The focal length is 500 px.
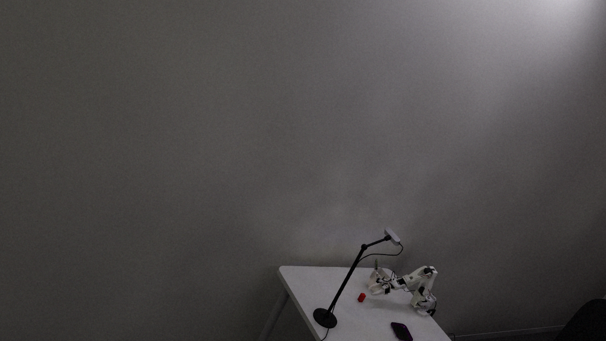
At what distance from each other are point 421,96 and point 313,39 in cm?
65.2

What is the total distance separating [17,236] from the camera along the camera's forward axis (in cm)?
172.8

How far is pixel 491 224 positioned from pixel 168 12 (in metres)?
2.35

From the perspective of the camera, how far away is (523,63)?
2406 mm

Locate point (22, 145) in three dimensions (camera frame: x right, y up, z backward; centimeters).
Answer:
(-87.4, 7.7, -157.5)

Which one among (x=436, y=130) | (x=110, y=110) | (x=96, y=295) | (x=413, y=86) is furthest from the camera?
(x=436, y=130)

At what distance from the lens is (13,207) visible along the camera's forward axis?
166.8cm

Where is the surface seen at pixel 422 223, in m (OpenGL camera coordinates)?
(0.665, -0.296, -2.738)

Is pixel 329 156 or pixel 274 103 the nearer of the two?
pixel 274 103

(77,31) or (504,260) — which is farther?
(504,260)

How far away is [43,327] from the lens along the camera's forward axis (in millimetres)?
1978

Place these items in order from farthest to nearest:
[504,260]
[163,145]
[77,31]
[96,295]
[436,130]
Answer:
[504,260] > [436,130] > [96,295] > [163,145] > [77,31]

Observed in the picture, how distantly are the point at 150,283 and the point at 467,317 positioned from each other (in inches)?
96.28

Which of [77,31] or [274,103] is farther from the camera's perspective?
[274,103]

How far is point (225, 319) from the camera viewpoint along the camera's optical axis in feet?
7.97

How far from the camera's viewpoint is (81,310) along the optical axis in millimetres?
2014

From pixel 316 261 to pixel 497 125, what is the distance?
1.18 m

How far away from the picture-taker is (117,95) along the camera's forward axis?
162.0cm

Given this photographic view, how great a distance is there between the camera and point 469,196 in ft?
9.20

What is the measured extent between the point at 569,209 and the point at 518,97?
133.5cm

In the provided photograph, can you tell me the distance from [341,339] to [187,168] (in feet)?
3.06

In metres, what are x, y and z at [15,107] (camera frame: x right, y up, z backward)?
(-0.857, 0.188, -1.507)

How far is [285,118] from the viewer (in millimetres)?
1959
